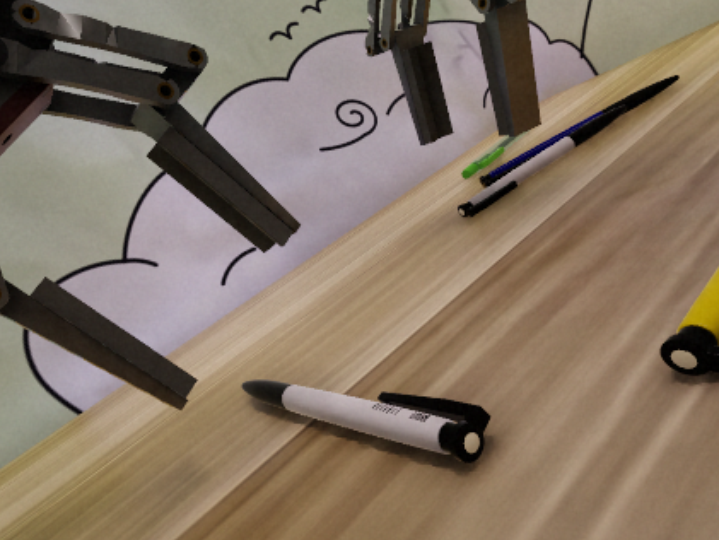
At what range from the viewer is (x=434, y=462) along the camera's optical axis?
13.0 cm

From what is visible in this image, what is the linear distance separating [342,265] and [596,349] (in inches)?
10.98

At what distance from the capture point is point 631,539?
0.292 feet

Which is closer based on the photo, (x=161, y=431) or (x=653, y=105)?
(x=161, y=431)

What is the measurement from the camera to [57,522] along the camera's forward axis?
0.212 meters

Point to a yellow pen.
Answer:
(709,340)

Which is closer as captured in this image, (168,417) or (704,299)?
(704,299)

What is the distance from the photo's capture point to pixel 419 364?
0.184 metres

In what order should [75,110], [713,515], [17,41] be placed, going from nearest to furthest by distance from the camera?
[713,515] → [17,41] → [75,110]

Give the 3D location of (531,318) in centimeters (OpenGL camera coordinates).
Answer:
(5.3, -1.6, -17.5)

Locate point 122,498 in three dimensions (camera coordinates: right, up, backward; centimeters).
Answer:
(-9.6, -9.2, -20.2)

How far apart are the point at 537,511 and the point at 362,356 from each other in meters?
0.119

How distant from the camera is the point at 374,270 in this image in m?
0.341

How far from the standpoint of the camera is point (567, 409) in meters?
0.126

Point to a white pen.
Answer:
(479, 199)

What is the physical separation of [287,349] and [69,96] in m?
0.157

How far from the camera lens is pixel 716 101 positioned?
304 mm

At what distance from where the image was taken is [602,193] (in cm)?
25.6

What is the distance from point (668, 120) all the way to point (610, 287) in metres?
0.196
